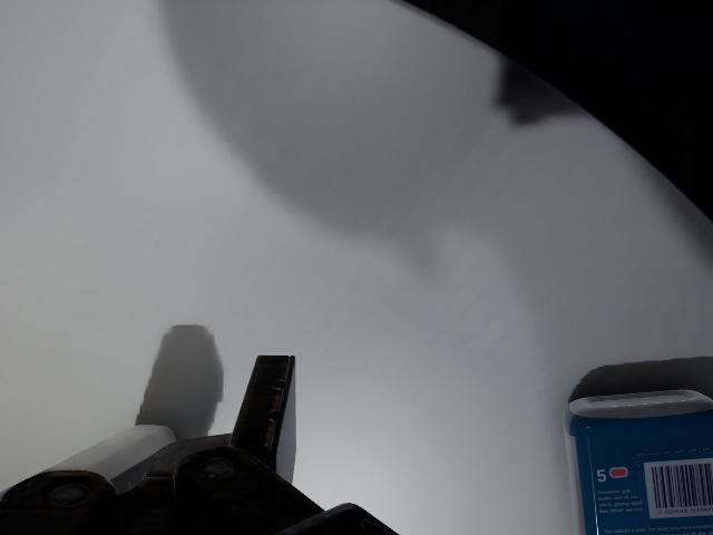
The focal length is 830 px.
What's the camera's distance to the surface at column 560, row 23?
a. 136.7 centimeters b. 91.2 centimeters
a.

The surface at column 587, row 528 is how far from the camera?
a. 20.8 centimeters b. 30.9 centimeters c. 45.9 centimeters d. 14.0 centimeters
b.

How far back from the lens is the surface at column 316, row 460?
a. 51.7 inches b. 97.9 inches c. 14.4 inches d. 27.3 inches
c.

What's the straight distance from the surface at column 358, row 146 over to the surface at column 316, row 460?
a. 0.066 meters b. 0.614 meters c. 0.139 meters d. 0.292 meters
c.

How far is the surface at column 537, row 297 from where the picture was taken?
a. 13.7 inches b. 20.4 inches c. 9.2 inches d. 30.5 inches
a.

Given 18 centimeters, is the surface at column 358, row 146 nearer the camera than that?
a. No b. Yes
a.

